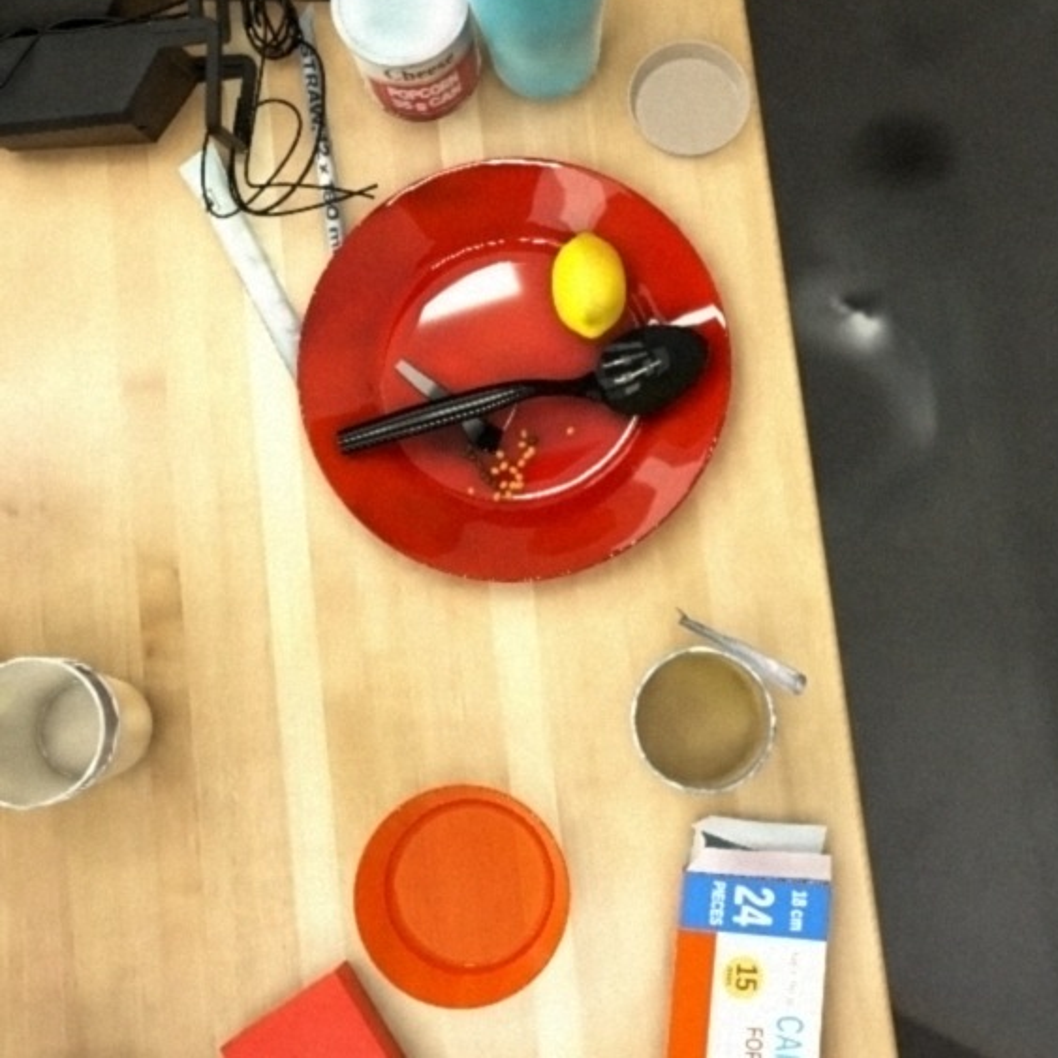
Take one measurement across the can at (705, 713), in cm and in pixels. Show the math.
True size ≈ 8.6 cm
Endpoints: (669, 785), (743, 641)
Size in pixels = √((743 − 669)² + (785 − 641)²) = 162 px
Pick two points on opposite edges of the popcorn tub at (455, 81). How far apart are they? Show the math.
True size ≈ 7.1 cm
Endpoints: (370, 94), (480, 59)
Size in pixels = √((480 − 370)² + (94 − 59)²) = 115 px
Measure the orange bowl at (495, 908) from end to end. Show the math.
True size ≈ 12.0 cm
Endpoints: (462, 783), (462, 1008)
Size in pixels = 1008 − 783 = 225 px
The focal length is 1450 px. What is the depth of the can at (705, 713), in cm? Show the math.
Depth = focal length × true size / size in pixels = 1450 × 8.6 / 162 = 77.0 cm
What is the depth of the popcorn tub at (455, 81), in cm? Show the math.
Depth = focal length × true size / size in pixels = 1450 × 7.1 / 115 = 89.5 cm
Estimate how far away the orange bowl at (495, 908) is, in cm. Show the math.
Depth = focal length × true size / size in pixels = 1450 × 12.0 / 225 = 77.3 cm
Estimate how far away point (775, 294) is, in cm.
89.4
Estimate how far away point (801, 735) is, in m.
0.852
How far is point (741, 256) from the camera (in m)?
0.898
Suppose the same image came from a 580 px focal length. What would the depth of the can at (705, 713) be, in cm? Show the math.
Depth = focal length × true size / size in pixels = 580 × 8.6 / 162 = 30.8 cm
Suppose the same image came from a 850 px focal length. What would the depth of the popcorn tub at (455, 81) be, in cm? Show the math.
Depth = focal length × true size / size in pixels = 850 × 7.1 / 115 = 52.5 cm
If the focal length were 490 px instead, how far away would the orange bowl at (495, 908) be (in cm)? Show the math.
Depth = focal length × true size / size in pixels = 490 × 12.0 / 225 = 26.1 cm
